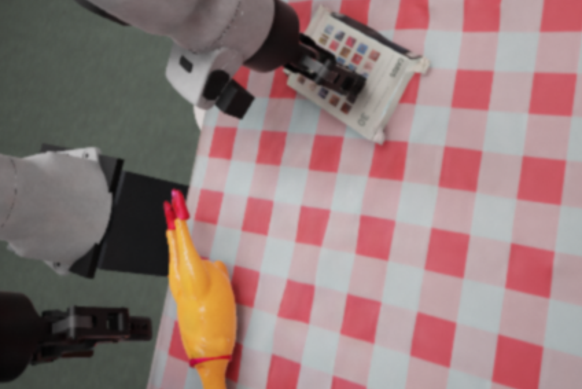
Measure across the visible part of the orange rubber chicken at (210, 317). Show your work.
True span ≈ 6.5 cm
Edges: (178, 325), (236, 312)
Span in pixels = √((236 - 178)² + (325 - 312)²) = 59 px
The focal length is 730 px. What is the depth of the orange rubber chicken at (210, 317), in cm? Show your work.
Depth = focal length × true span / span in pixels = 730 × 6.5 / 59 = 80.4 cm
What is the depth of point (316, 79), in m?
0.705
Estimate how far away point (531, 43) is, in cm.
69.7
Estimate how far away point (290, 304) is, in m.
0.788
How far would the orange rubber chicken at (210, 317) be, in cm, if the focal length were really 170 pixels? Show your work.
Depth = focal length × true span / span in pixels = 170 × 6.5 / 59 = 18.7 cm
